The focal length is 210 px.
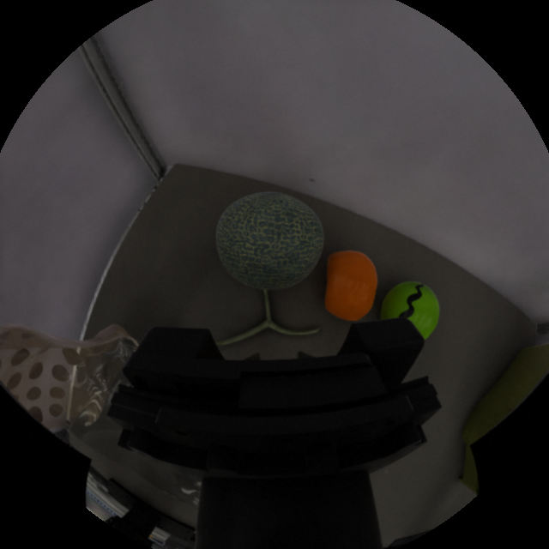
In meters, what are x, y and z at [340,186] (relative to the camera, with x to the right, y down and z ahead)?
(0.102, -0.135, 0.288)

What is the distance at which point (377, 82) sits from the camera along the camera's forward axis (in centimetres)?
12.0

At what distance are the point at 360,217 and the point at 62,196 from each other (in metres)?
0.513

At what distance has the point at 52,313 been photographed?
226mm

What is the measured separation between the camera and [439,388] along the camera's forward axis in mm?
232

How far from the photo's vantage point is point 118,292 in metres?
0.287

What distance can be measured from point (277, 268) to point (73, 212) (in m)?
0.373

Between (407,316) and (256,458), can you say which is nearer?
(256,458)

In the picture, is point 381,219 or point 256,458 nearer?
point 256,458

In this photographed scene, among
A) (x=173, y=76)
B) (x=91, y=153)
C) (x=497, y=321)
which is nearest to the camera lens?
(x=173, y=76)

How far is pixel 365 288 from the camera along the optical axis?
212 millimetres

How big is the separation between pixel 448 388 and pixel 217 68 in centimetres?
58.3

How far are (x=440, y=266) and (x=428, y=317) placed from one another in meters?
0.175

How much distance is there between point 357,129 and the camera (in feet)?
0.610

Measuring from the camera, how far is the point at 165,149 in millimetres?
332

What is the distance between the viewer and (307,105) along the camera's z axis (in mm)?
179

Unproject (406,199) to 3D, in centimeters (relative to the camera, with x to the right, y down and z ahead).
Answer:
(19.3, -11.0, 24.7)
